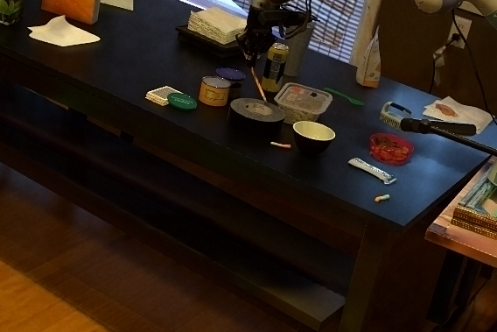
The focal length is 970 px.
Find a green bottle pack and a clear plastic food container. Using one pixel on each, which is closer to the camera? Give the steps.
Green bottle pack: pixel (6, 13), depth ≈ 304.7 cm
Clear plastic food container: pixel (300, 109), depth ≈ 271.8 cm
Depths: 271.8 < 304.7
Answer: clear plastic food container
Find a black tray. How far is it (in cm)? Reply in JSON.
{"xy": [211, 45], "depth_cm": 317.8}
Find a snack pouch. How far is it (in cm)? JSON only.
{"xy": [373, 59], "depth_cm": 313.7}
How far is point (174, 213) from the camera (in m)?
2.76
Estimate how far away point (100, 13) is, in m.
3.37
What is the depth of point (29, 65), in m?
2.87
